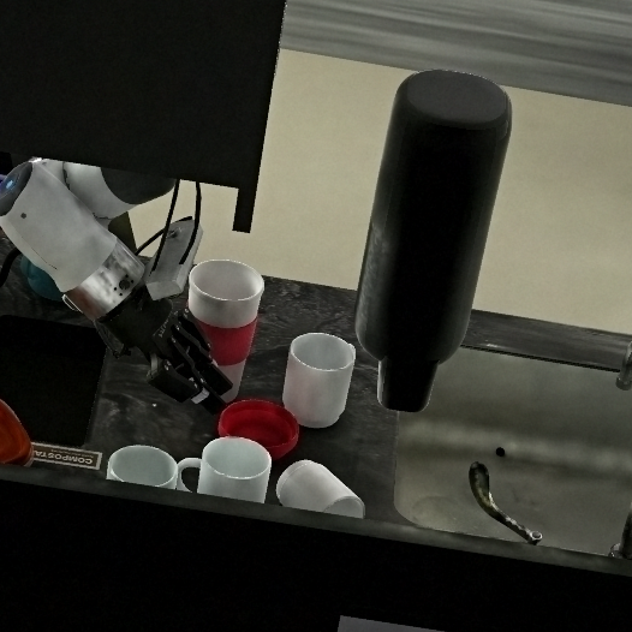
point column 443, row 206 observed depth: 2.5 m.
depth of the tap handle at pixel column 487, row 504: 2.9 m.
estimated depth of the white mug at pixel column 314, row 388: 3.0 m.
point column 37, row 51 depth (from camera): 2.5 m.
